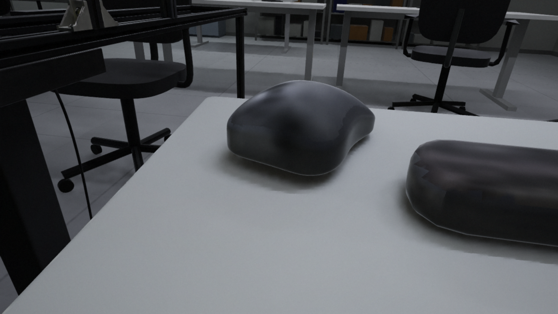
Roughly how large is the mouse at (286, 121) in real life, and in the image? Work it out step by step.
Actual span ≈ 6.4 cm
Edges: (238, 107), (356, 142)
Span in pixels = √((356 - 238)² + (142 - 107)²) = 123 px
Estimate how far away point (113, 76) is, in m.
1.26
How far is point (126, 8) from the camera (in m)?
1.48
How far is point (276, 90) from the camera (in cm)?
16.8
